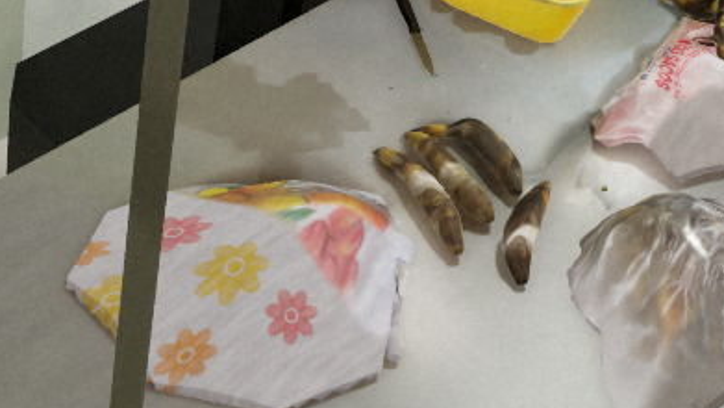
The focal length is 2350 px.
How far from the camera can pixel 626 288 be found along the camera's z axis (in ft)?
8.33

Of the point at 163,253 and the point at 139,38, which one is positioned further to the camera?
the point at 139,38

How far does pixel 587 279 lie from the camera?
2566 millimetres

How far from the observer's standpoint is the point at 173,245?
250.2 cm

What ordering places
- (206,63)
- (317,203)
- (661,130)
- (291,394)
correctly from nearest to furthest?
(291,394) < (317,203) < (661,130) < (206,63)

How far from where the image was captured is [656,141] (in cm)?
271.2

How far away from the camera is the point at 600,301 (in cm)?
253.8

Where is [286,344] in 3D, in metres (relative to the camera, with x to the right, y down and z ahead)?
(-0.079, 0.145, 2.437)

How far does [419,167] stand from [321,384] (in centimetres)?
33.1

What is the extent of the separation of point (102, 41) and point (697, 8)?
1.20 m

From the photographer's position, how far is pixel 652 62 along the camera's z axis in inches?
109.95

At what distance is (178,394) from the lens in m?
2.39

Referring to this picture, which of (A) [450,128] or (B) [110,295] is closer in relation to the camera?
(B) [110,295]

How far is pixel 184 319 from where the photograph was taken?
95.97 inches

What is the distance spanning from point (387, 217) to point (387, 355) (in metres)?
0.18

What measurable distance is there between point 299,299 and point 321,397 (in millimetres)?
117

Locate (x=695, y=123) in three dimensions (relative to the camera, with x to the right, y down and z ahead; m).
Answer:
(0.387, -0.094, 2.733)
